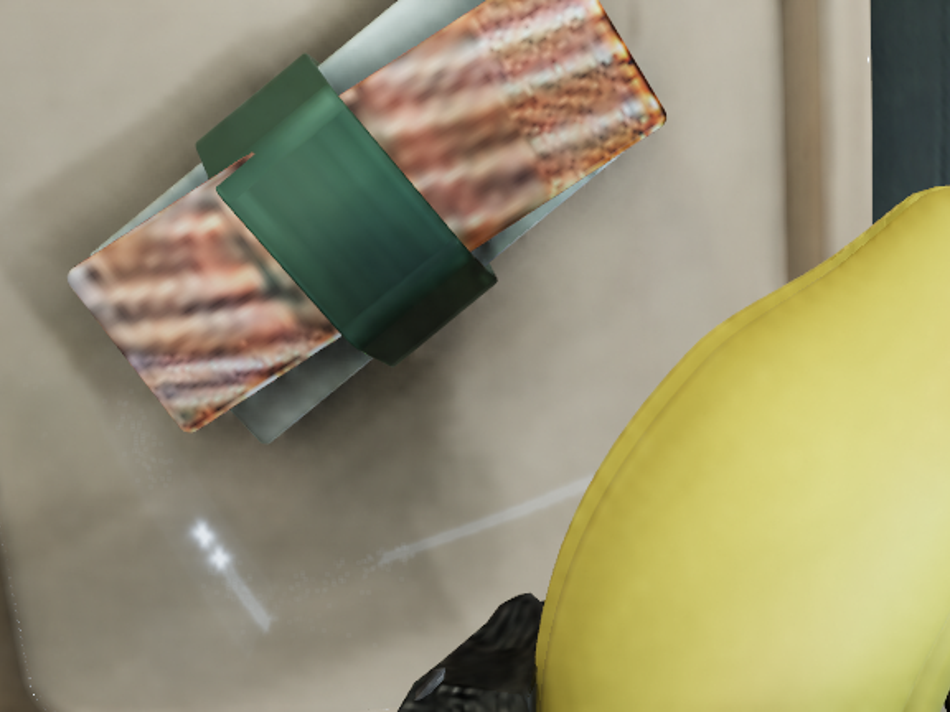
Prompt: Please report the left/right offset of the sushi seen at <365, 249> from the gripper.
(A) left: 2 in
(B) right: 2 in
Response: A

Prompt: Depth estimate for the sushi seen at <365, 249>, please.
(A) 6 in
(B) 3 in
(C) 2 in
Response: A

